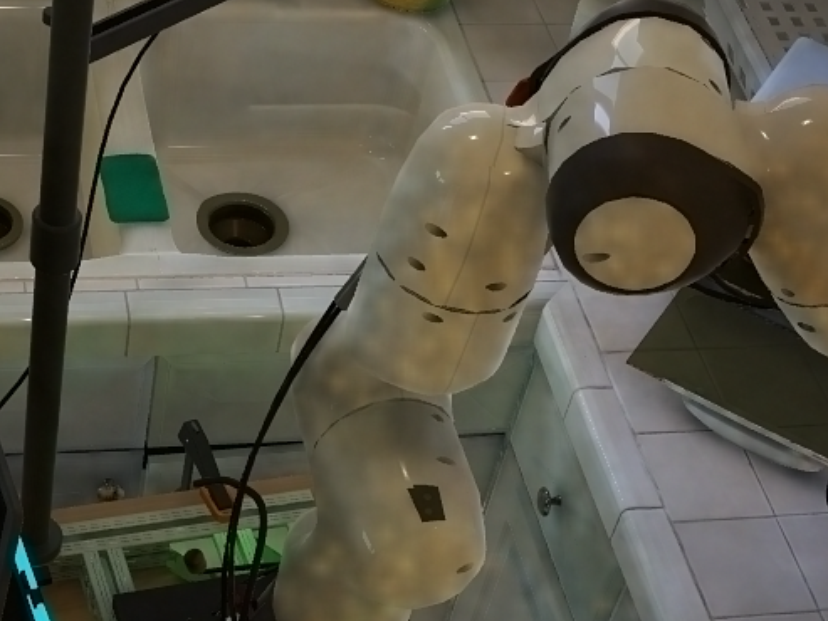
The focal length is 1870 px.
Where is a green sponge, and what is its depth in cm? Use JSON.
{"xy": [133, 197], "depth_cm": 199.0}
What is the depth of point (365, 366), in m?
1.26
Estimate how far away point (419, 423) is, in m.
1.32
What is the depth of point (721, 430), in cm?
181.4
